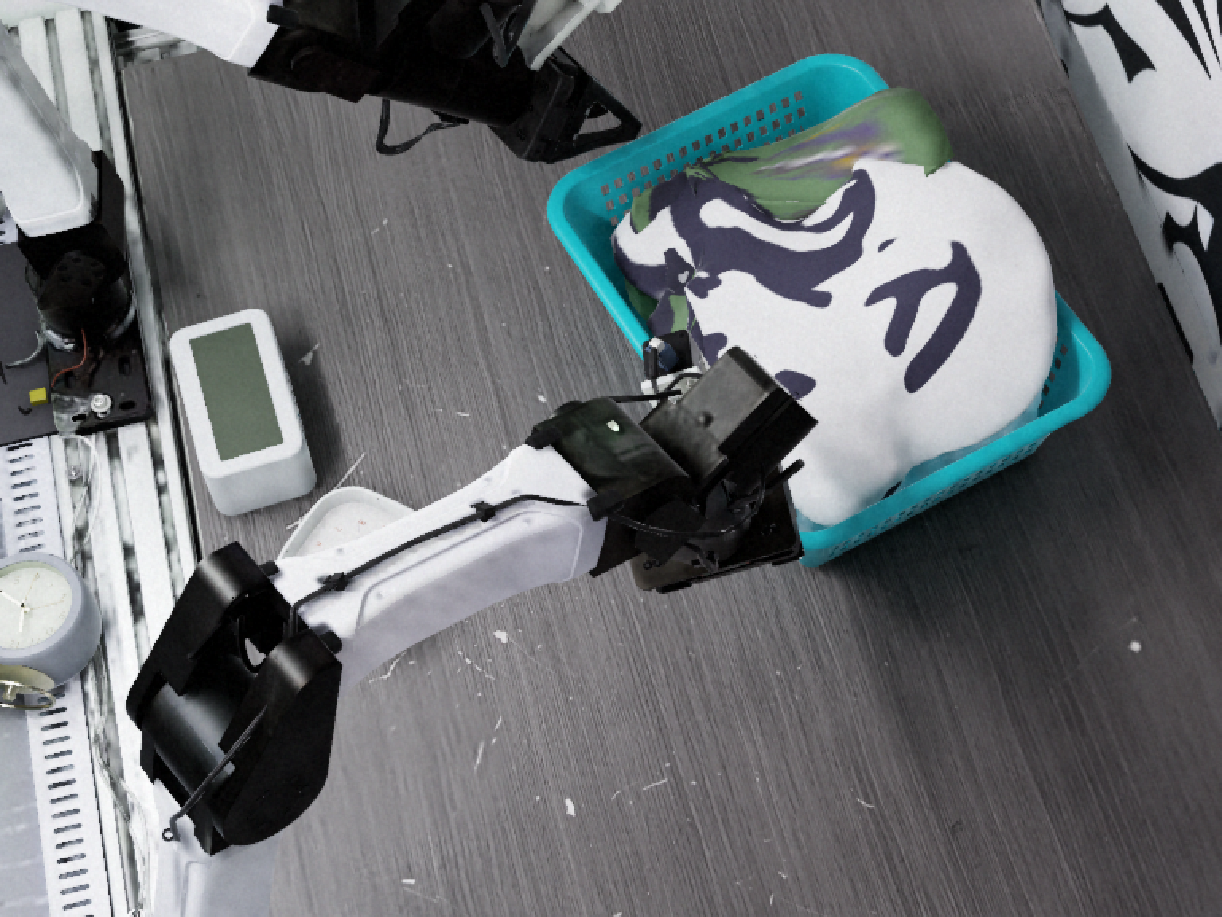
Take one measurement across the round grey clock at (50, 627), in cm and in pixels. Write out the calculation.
Physical span ≈ 10.5 cm
Opposite edges: (50, 554), (50, 708)
Span in pixels = 708 − 554 = 154 px
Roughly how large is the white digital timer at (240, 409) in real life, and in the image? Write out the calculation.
Physical span ≈ 14.3 cm
Opposite edges: (215, 318), (268, 506)
Span in pixels = √((268 − 215)² + (506 − 318)²) = 195 px
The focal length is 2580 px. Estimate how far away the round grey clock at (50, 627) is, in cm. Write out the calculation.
Distance = focal length × physical span / span in pixels = 2580 × 10.5 / 154 = 175.9 cm
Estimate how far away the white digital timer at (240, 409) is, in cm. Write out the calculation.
Distance = focal length × physical span / span in pixels = 2580 × 14.3 / 195 = 189.2 cm
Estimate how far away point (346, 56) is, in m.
1.65
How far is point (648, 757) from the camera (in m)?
1.70
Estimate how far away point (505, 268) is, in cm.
191.8
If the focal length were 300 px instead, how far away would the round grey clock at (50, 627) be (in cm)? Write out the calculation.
Distance = focal length × physical span / span in pixels = 300 × 10.5 / 154 = 20.5 cm
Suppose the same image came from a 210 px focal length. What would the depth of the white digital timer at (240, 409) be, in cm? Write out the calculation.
Distance = focal length × physical span / span in pixels = 210 × 14.3 / 195 = 15.4 cm
